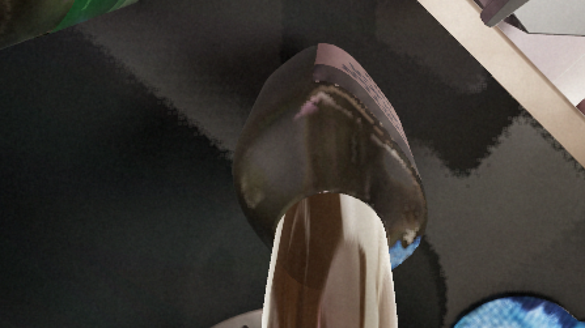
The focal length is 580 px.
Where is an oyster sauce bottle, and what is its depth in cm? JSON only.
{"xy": [346, 183], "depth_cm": 15.9}
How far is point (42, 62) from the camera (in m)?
0.318
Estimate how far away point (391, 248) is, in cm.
16.8
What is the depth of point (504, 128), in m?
0.327
